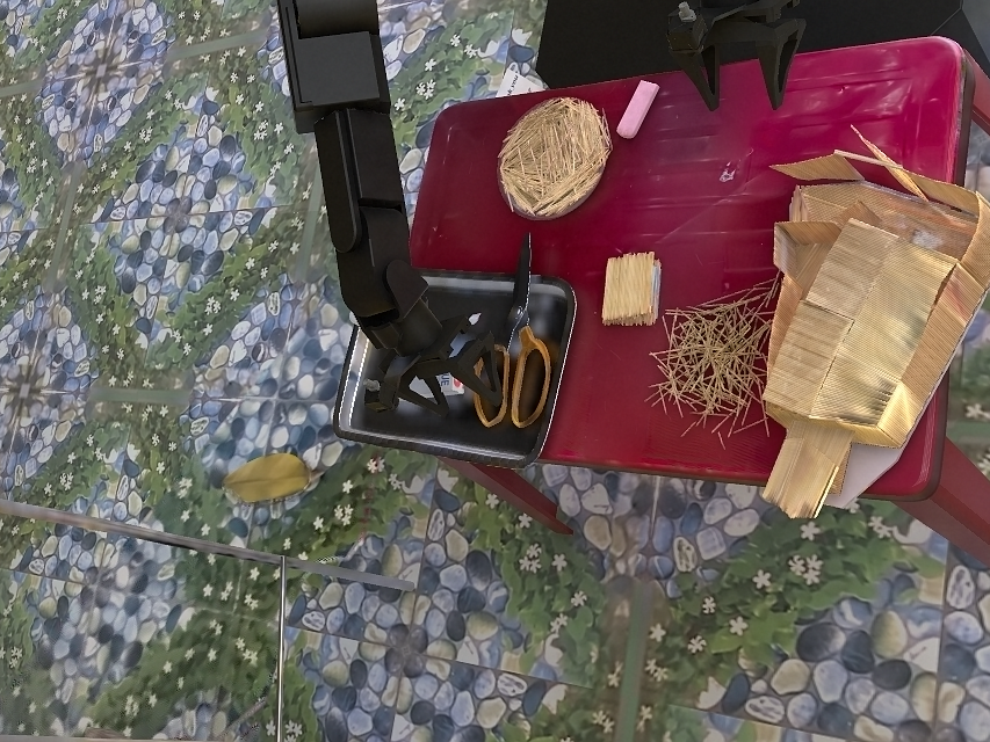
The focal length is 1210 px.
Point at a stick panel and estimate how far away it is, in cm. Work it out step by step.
Position in the image: (631, 296)
Edge pixels: (626, 317), (633, 255)
Size in the image = √((633 − 626)² + (317 − 255)²) = 62 px
Actual size ≈ 7.0 cm
Distance from the camera = focal length × actual size ÷ size in the image = 1210 × 7.0 ÷ 62 = 136.6 cm
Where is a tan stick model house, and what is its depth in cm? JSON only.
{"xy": [867, 337], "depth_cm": 103.0}
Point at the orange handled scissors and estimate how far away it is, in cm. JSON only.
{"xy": [513, 320], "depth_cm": 136.1}
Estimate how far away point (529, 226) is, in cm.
140.6
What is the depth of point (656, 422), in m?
1.24
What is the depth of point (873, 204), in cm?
115.4
